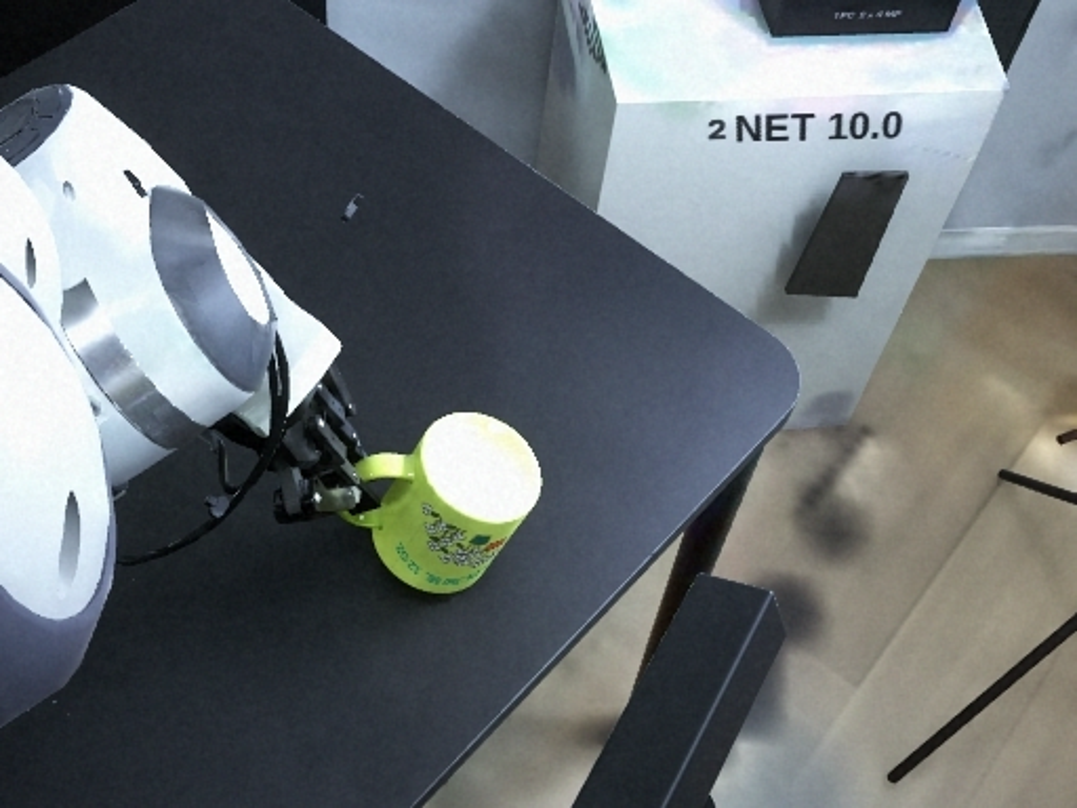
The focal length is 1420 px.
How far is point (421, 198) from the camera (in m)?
1.178
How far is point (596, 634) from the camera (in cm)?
180.6
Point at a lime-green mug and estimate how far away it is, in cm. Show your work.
Position in the image: (428, 499)
Opposite edges: (380, 557), (510, 427)
Size in the image = sqrt((510 - 380)^2 + (557 - 427)^2) = 184 px
Actual size ≈ 12.4 cm
Distance from the camera = focal length * actual size / size in the image = 1420 * 12.4 / 184 = 95.7 cm
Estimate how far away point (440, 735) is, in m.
0.913
